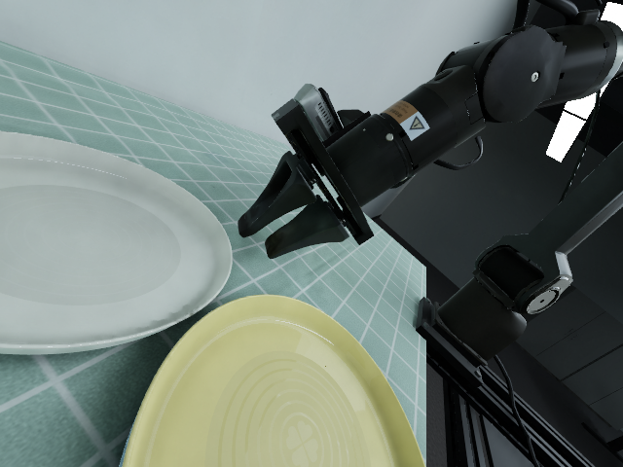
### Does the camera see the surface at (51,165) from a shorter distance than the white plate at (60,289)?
no

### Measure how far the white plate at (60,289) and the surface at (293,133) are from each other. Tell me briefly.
I'd say 162 millimetres.

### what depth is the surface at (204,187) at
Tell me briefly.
Its depth is about 333 millimetres.

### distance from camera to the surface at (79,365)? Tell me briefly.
132 millimetres from the camera.

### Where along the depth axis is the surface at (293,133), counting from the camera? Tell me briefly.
That's 175 millimetres.

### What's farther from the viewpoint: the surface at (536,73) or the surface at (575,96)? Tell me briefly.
The surface at (575,96) is farther.

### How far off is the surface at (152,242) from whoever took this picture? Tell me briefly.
Approximately 210 millimetres.

